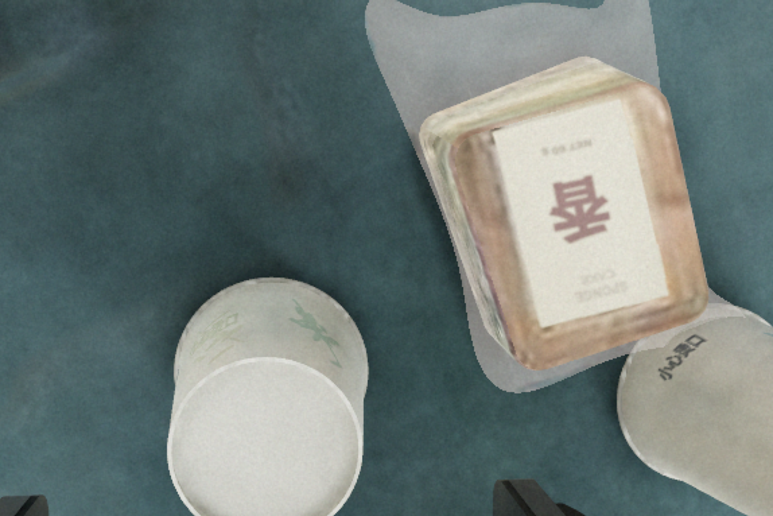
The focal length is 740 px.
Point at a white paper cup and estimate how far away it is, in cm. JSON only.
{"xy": [303, 457], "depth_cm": 20.3}
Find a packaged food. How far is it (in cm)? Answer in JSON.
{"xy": [597, 193], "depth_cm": 24.0}
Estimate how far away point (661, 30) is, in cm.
26.9
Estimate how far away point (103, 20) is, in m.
0.255
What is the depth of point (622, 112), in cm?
23.7
